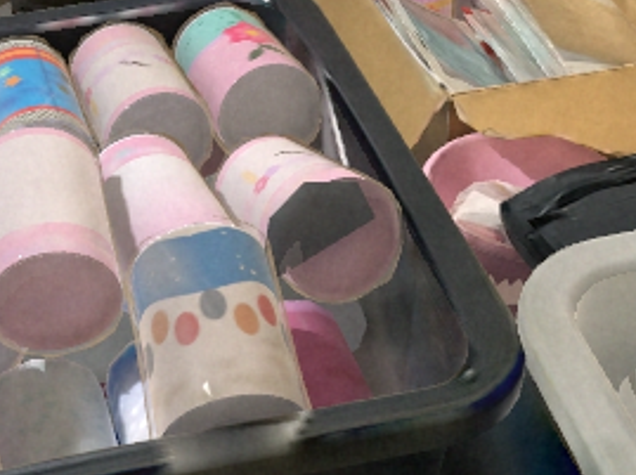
which one is more distant the pastel cylindrical container near (27, 197) or pixel (587, 3)
pixel (587, 3)
What is the distance between the camera and pixel (592, 284)? Measure in mm.
597
Give the depth of pixel (540, 239) relative to the camera. Measure in mm.
991
How far into the scene is pixel (632, 116), counting from the camera? Measure in mm.
1109
So how far away from us is the dotted cylindrical container near (242, 365) in this picture? Measure in mm.
533
